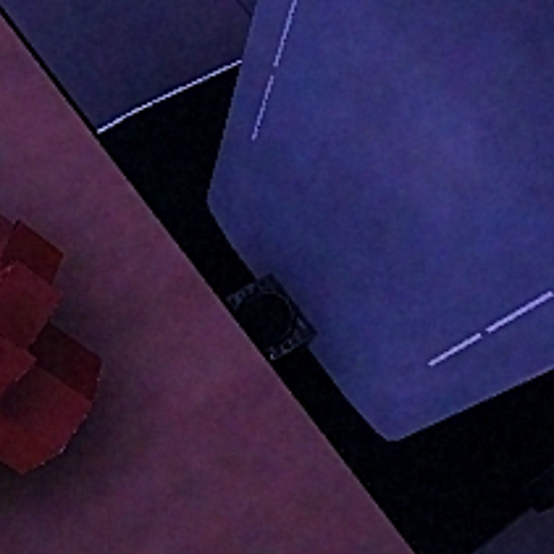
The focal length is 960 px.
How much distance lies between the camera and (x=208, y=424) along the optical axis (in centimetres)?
15.0

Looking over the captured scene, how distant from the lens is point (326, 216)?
0.76 meters

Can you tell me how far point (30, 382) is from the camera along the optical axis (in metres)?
0.12

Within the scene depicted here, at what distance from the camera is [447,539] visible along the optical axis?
2.716ft

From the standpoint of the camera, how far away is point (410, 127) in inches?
25.29

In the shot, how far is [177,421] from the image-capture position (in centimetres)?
14.8

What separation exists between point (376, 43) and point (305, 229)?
19.5 centimetres

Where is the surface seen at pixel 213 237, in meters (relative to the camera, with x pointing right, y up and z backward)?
(-0.060, 0.036, -0.900)

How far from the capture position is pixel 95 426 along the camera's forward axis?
0.14 m

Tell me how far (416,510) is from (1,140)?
725mm

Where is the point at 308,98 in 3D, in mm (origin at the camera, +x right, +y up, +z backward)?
(21, 127, -712)

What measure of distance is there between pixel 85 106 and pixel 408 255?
0.54 meters

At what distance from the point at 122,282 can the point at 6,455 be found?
4.1cm

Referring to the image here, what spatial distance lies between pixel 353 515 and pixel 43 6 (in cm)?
110.1

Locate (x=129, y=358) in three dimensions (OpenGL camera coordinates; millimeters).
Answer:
(-23, -13, -151)

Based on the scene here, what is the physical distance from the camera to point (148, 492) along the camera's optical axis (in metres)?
0.14

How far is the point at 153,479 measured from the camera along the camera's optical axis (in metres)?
0.14

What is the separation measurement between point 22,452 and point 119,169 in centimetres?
6.1
